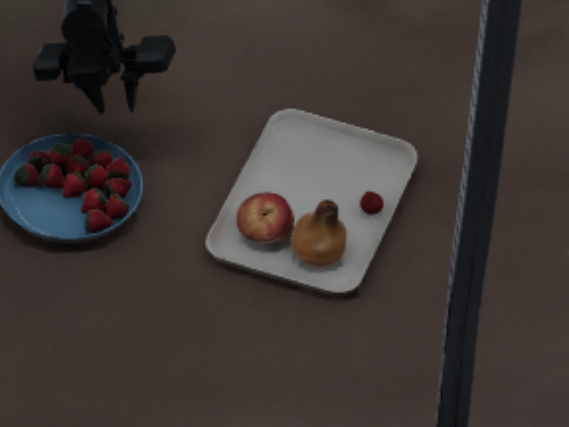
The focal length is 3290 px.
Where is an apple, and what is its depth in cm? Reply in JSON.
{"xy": [259, 218], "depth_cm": 444.3}
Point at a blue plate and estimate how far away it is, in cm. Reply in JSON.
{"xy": [68, 220], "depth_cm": 447.6}
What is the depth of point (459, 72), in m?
4.753
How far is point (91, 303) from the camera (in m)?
4.379
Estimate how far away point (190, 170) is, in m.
4.570
